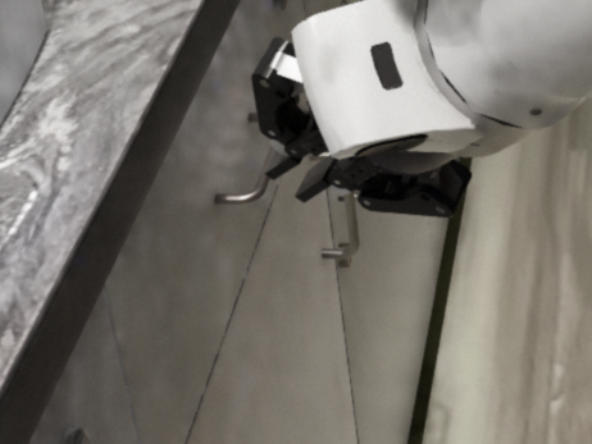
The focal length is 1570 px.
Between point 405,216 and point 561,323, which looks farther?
point 561,323

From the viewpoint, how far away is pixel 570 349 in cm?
188.0

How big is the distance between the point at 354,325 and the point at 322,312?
5.80 inches

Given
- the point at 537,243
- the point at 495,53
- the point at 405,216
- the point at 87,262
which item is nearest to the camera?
the point at 495,53

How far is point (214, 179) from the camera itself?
0.95 metres

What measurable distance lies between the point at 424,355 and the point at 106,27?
1.07 m

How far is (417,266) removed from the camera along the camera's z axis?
1818 mm

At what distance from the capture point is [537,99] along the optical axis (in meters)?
0.67

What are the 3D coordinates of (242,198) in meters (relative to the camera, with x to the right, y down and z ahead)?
(-0.032, -0.014, 0.950)

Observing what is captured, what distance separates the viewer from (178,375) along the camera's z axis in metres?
0.88

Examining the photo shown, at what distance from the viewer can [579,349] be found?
6.162 ft

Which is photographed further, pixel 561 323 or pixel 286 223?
pixel 561 323

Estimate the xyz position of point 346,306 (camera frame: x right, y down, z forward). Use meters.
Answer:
(0.044, 0.074, 1.382)

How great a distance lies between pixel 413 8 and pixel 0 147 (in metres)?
0.22

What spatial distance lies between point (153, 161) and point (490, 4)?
229 mm

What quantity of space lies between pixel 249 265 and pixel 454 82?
1.262ft

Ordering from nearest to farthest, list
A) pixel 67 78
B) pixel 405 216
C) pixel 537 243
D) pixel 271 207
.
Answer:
pixel 67 78 < pixel 271 207 < pixel 405 216 < pixel 537 243

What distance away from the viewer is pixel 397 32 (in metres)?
0.69

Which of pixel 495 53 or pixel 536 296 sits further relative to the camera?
pixel 536 296

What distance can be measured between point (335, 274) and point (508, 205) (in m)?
0.87

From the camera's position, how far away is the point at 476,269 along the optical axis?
204.2cm

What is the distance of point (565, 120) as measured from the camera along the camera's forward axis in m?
2.33

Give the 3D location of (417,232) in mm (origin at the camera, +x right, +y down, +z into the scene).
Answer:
(140, 12, 1818)
